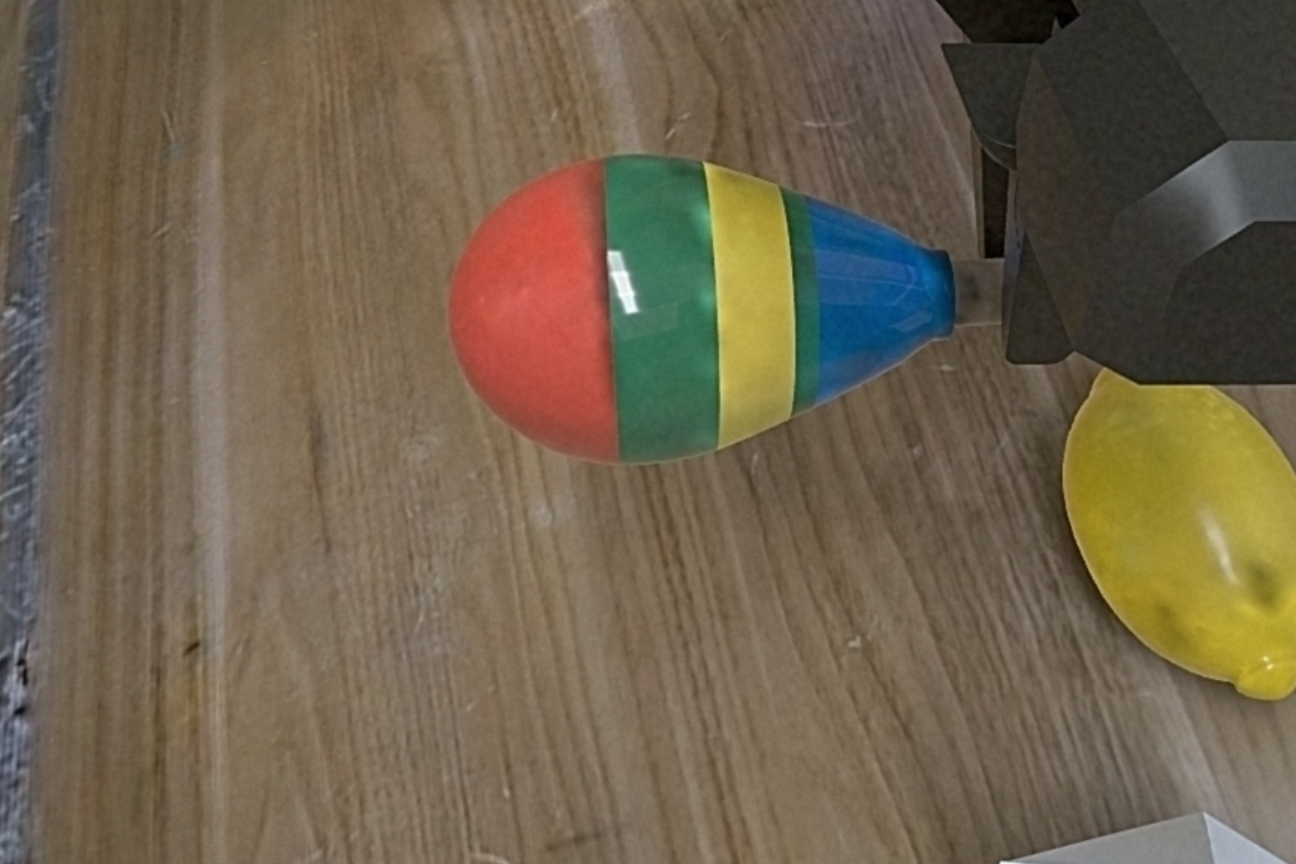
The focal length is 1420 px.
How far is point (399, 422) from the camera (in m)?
0.500
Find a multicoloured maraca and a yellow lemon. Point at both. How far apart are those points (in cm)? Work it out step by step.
Multicoloured maraca: pixel (722, 343), depth: about 23.8 cm
Yellow lemon: pixel (1214, 597), depth: about 34.0 cm
Gap across the image: about 13.7 cm
Depth gap = 34.0 - 23.8 = 10.2 cm
Straight-line distance = sqrt(gap across the image^2 + depth gap^2) = sqrt(13.7^2 + 10.2^2) = 17.1 cm
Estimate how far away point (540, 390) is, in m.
0.242
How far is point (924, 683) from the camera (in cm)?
40.0
